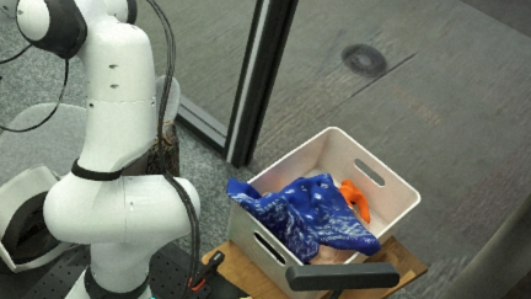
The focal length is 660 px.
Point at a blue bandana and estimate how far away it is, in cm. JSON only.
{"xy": [317, 201], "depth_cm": 152.7}
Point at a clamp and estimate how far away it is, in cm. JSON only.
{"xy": [207, 270], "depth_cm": 142.9}
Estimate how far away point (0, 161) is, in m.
1.980
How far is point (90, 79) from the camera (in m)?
1.004
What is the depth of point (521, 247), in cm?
62.0
